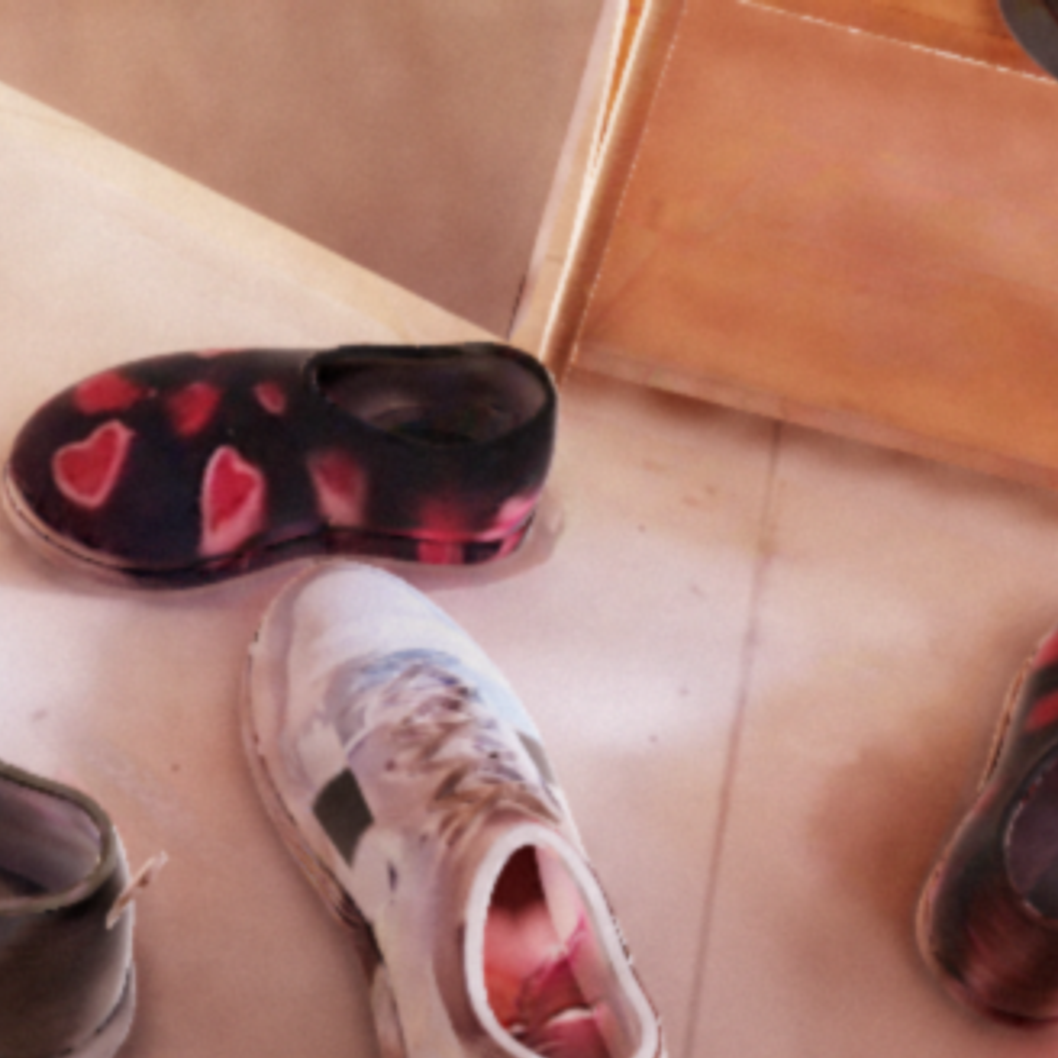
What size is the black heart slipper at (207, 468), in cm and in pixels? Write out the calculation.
Actual span ≈ 20.3 cm
Opposite edges: (3, 476), (554, 455)
Apparent span = √((554 − 3)² + (476 − 455)²) = 551 px
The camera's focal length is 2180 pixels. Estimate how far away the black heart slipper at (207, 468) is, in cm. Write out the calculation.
Depth = focal length × actual span / apparent span = 2180 × 20.3 / 551 = 80.3 cm
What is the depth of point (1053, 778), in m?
0.83
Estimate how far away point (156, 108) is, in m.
0.81
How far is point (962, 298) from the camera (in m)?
0.93
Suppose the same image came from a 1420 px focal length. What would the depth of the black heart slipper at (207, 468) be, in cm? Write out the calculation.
Depth = focal length × actual span / apparent span = 1420 × 20.3 / 551 = 52.3 cm
